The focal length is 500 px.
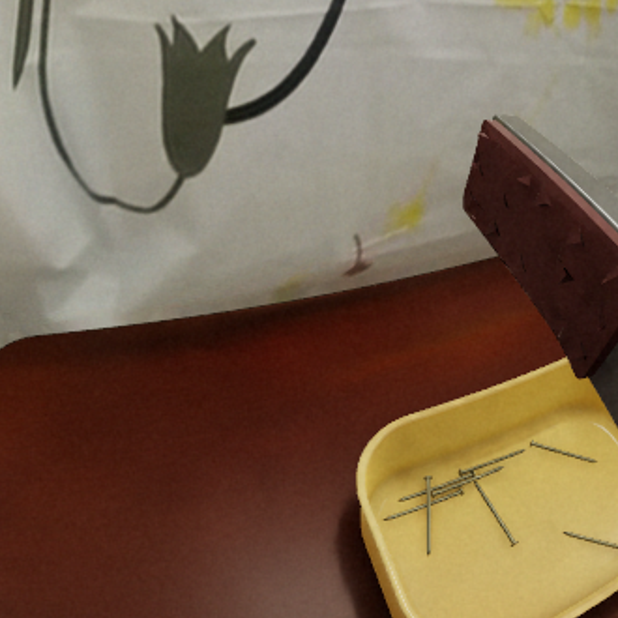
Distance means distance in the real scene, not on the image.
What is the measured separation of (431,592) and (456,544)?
0.038 metres

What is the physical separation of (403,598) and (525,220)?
227 mm

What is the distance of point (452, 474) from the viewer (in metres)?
0.351

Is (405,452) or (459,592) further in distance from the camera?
(405,452)

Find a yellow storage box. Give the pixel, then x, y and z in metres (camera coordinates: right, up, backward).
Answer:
(478,592), at (0.112, -0.183, -0.280)

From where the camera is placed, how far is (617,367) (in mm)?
53

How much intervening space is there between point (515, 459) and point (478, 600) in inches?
4.52

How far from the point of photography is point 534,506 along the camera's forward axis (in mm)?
324

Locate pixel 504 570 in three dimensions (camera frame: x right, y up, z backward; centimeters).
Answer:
(13.2, -17.5, -29.0)

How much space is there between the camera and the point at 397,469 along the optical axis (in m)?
0.344

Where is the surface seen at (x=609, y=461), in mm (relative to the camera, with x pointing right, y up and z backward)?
(237, -130, -344)

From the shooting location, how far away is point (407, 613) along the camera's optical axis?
0.221m

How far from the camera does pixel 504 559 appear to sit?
0.972ft

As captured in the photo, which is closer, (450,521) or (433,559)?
(433,559)

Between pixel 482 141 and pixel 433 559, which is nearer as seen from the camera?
pixel 482 141

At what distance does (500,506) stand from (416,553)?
0.069 metres

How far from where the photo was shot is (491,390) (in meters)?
0.333

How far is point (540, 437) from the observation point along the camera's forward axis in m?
0.370
